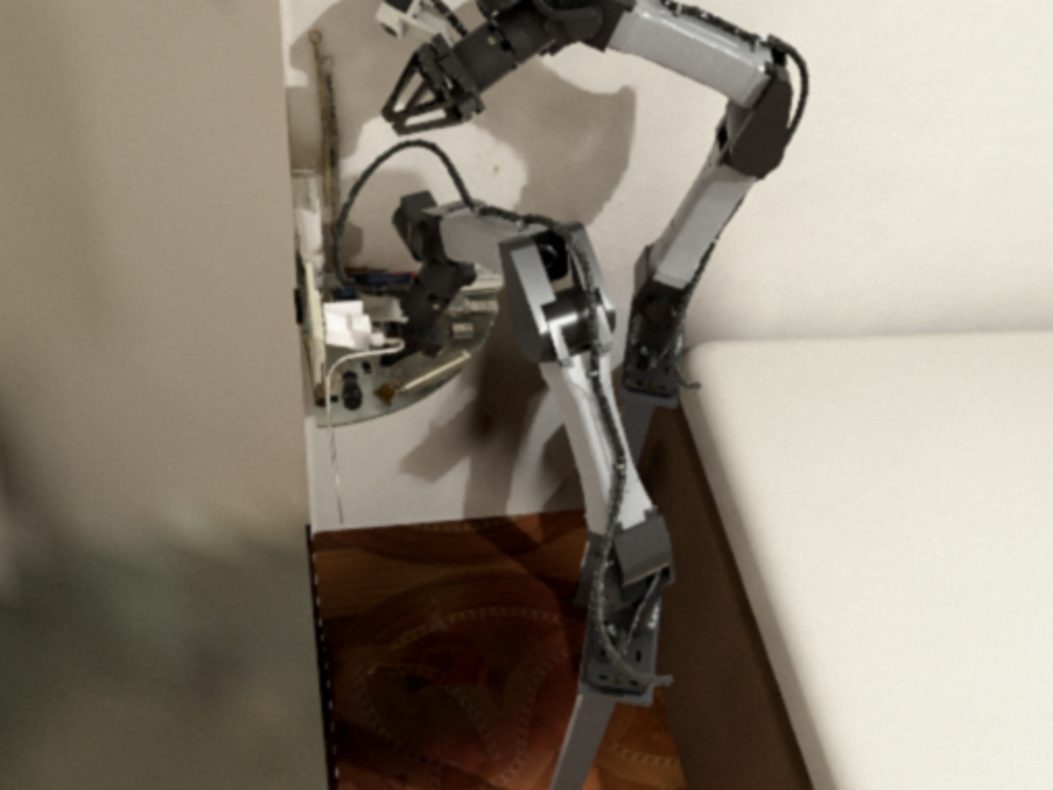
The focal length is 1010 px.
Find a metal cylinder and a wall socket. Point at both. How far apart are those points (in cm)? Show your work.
Metal cylinder: at (448, 368), depth: about 137.9 cm
Wall socket: at (318, 347), depth: about 107.6 cm
Difference in the image plane: about 9.5 cm
Depth difference = 137.9 - 107.6 = 30.3 cm
Total distance = sqrt(difference in the image plane^2 + depth difference^2) = sqrt(9.5^2 + 30.3^2) = 31.8 cm
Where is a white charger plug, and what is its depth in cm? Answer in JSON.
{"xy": [355, 330], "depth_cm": 111.1}
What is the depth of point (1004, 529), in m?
1.647
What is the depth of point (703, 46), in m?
1.089
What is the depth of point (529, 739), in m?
1.874
